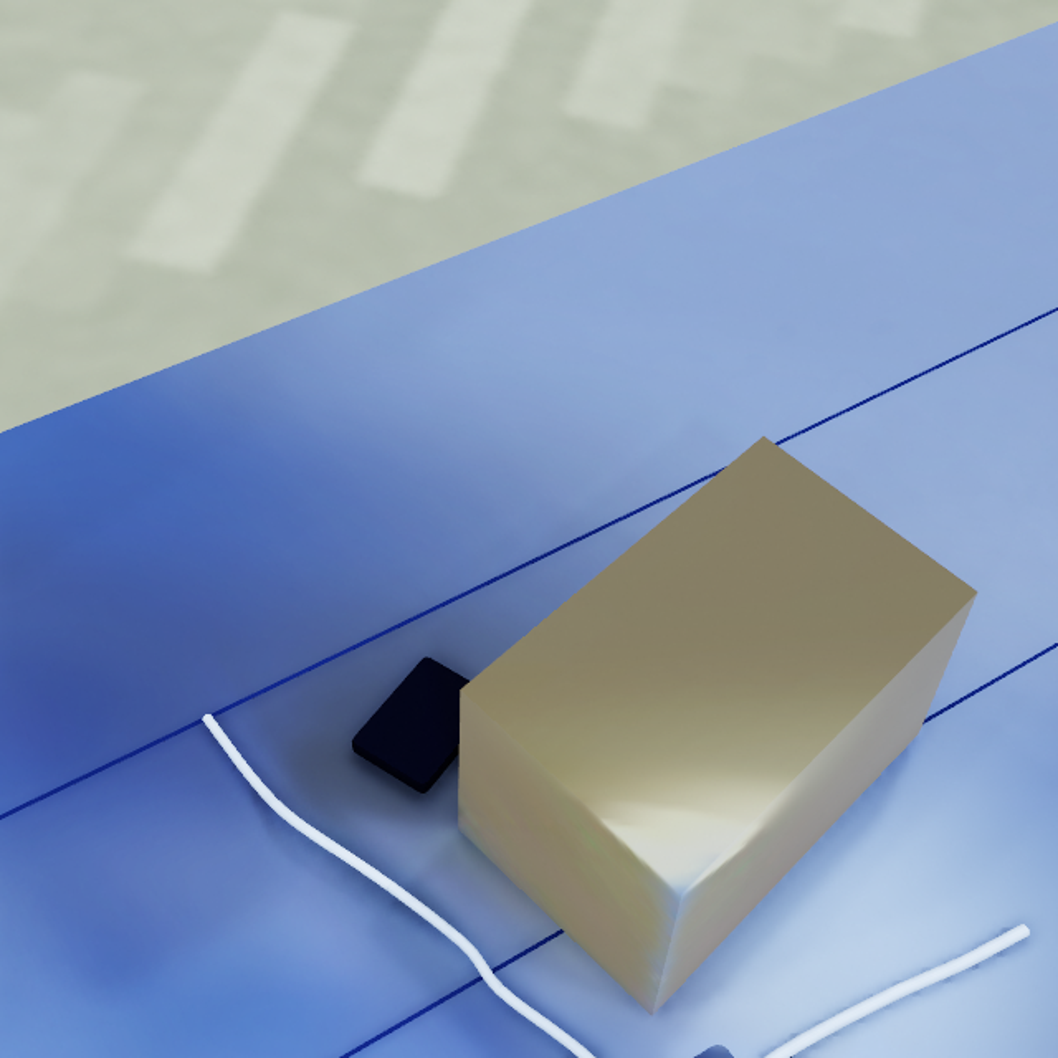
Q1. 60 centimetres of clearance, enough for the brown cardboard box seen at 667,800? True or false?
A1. True

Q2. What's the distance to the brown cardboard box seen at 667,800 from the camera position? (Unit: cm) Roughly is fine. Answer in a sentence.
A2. The z-distance from the camera to the brown cardboard box seen at 667,800 is 73 centimetres.

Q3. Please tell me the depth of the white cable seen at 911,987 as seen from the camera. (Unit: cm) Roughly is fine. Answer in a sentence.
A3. Relative to the camera, the white cable seen at 911,987 sits at a depth of 81 centimetres.

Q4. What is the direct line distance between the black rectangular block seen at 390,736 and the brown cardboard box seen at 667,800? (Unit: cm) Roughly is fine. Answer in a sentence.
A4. The straight-line distance between the black rectangular block seen at 390,736 and the brown cardboard box seen at 667,800 is 20 centimetres.

